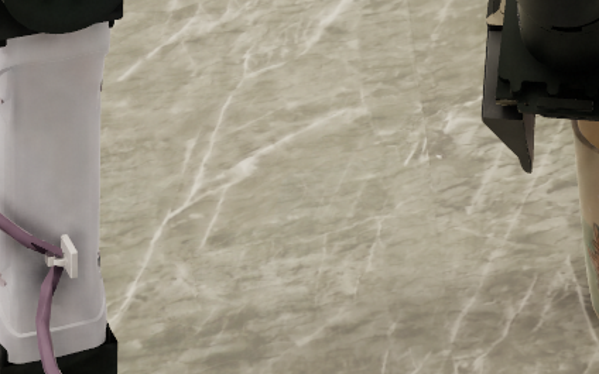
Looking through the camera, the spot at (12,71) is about 4.0 ft away.
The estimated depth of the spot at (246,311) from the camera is 5.2 ft.
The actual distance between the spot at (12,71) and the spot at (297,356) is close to 1.3 ft.
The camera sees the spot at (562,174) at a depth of 5.5 ft.
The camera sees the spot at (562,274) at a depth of 5.2 ft.
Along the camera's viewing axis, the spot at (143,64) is 5.9 ft out.
